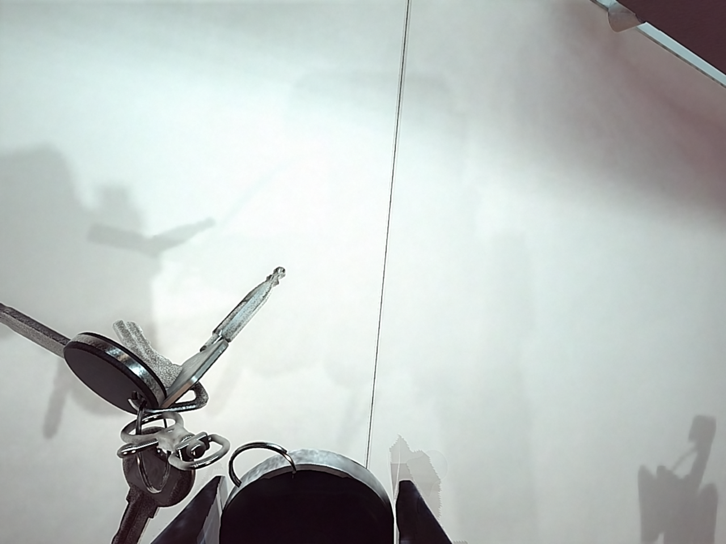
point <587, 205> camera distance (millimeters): 360
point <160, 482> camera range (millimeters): 125
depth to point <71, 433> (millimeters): 184
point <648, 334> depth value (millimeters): 427
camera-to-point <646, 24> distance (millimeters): 384
